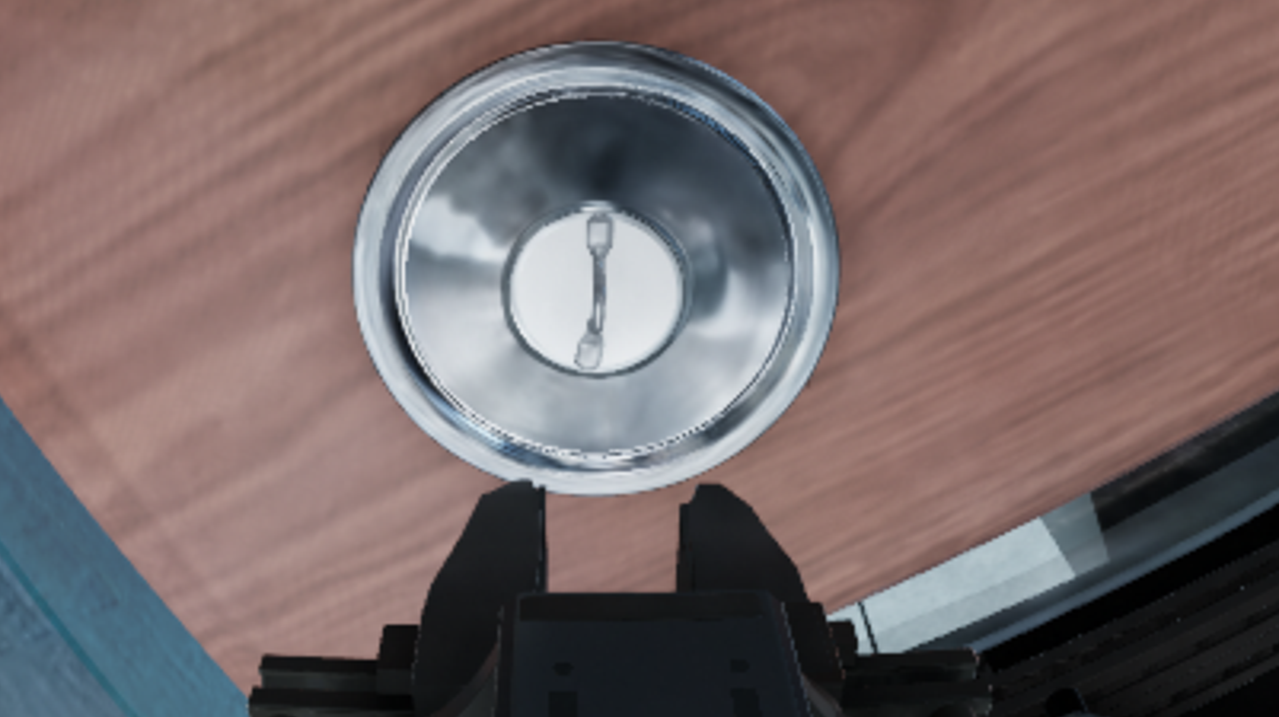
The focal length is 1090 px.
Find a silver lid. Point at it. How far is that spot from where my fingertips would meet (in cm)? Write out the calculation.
Where the fingertips would meet: at (609, 532), depth ~ 17.9 cm
Silver lid: at (684, 262), depth ~ 21.4 cm
Ahead = object depth - fingertip depth = 21.4 - 17.9 = 3.5 cm
Right of the fingertips ~ 1.6 cm
Down from the fingertips ~ -4.8 cm
Distance = sqrt(ahead**2 + right**2 + down**2) = sqrt(3.5**2 + 1.6**2 + (-4.8)**2) = 6.2 cm
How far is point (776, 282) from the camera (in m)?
0.219
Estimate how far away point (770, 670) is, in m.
0.097
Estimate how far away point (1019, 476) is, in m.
0.242
